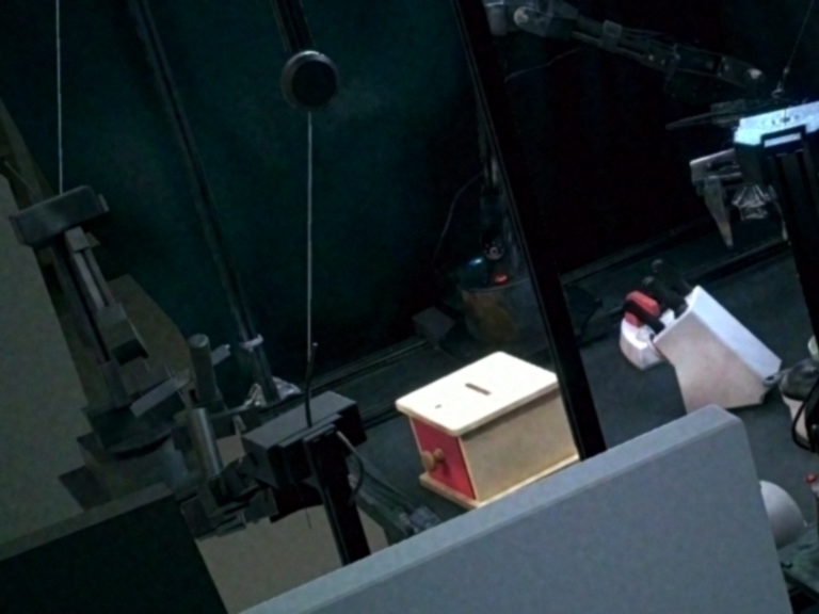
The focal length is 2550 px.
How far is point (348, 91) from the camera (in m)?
3.387
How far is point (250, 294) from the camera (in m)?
3.330
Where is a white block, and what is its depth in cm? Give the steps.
Position in the image: (709, 344)
Edges: (681, 394), (743, 326)
Size in the image = √((743 − 681)² + (394 − 326)²) = 92 px
Physical size ≈ 11.1 cm
Depth = focal length × physical size / size in the image = 2550 × 11.1 / 92 = 307.7 cm
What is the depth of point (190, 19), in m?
3.202
